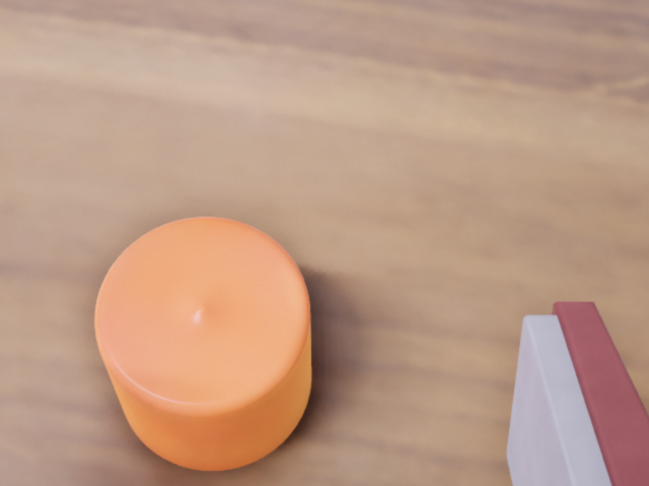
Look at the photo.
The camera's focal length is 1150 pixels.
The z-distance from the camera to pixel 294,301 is six inches.
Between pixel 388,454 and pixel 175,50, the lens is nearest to pixel 388,454.
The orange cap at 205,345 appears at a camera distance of five inches.
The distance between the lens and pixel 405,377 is six inches.
